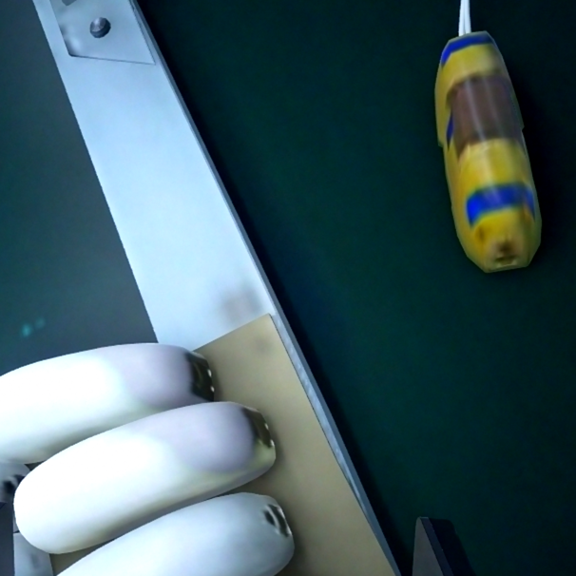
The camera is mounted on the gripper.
**Question:** teleop check: sideways distance from claw to the yellow toy? Give it in cm.
**Answer:** 8.2 right

**Question:** On which side, left or right, of the fingers is the point at column 430, row 361?
**Answer:** right

**Question:** I need the distance from the fingertips to the point at column 236, row 84. Give it in cm. Number only.
**Answer:** 22.8

**Question:** Still short of the yellow toy after the jaws advance 5 cm straight ahead? Reply YES or NO.
**Answer:** YES

